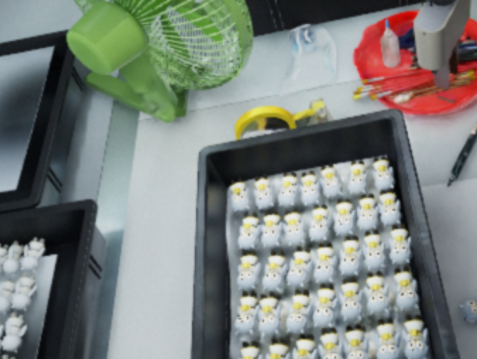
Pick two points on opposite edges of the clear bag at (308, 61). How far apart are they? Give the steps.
Actual span ≈ 9.4 cm
Endpoints: (290, 59), (335, 66)
Span in the image = √((335 − 290)² + (66 − 59)²) = 46 px
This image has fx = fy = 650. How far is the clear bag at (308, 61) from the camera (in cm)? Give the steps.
Distance = focal length × actual span / span in the image = 650 × 9.4 / 46 = 132.8 cm
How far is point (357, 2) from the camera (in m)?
1.339
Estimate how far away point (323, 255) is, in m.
0.897
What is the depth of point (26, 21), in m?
1.587
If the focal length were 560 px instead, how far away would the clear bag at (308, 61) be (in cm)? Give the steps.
Distance = focal length × actual span / span in the image = 560 × 9.4 / 46 = 114.4 cm
